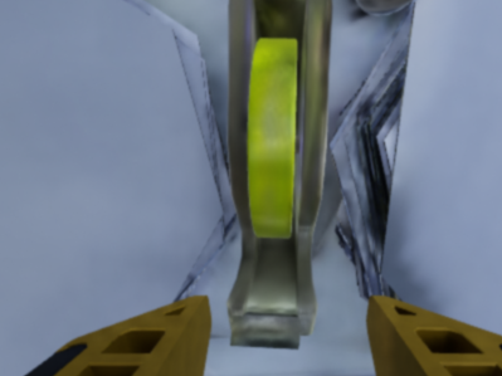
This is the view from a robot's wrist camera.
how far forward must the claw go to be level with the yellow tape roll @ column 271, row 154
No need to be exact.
5 cm

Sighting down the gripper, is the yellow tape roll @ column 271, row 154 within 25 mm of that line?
no

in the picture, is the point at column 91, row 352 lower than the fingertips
yes

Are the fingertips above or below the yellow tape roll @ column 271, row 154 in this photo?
below

